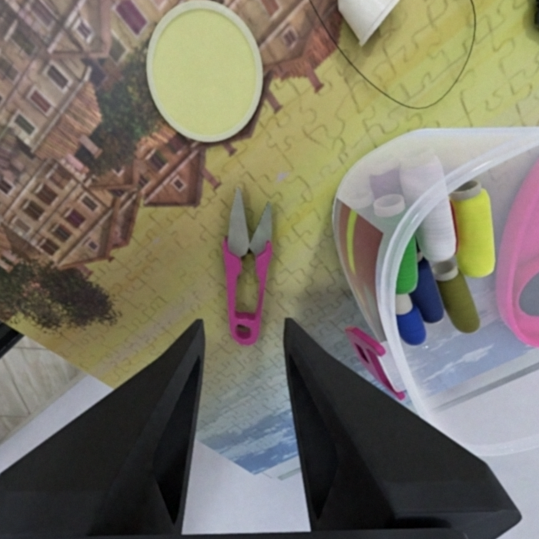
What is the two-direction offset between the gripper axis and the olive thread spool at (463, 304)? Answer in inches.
4.8 inches right, 0.4 inches down
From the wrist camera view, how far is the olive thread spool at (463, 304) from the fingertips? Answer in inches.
5.0 inches
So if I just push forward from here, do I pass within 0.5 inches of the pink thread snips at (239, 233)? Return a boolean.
False
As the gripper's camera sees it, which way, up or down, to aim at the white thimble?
Up
